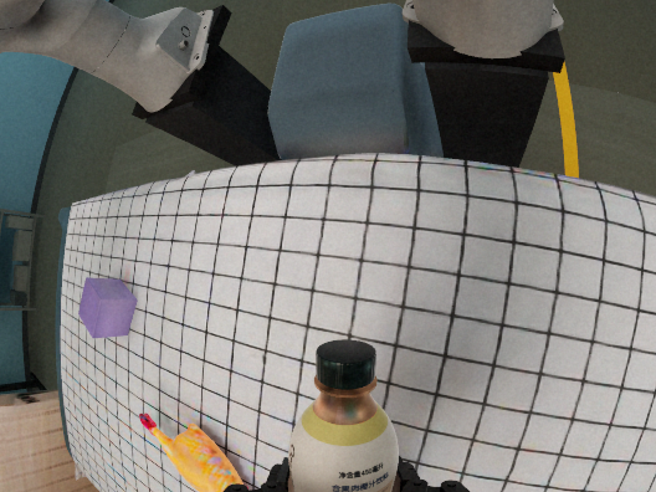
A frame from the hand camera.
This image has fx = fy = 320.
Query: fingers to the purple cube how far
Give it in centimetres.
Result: 42.2 centimetres
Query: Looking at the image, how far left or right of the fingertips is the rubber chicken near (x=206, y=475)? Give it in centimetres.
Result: 15.6 centimetres to the left
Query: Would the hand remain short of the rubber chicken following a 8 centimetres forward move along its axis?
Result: yes
